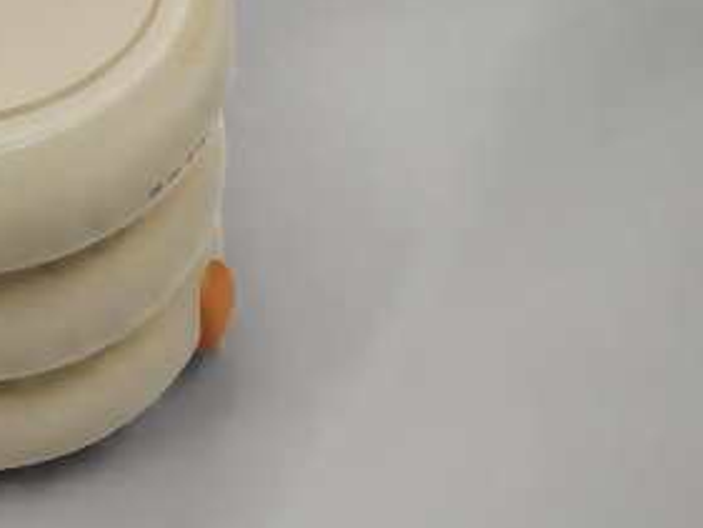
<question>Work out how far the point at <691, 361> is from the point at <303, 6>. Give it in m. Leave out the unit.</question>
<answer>0.138</answer>
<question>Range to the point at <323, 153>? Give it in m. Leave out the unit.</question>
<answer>0.399</answer>
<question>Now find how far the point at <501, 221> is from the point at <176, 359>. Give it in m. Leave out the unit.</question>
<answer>0.096</answer>
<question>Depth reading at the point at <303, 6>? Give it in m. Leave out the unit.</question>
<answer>0.431</answer>
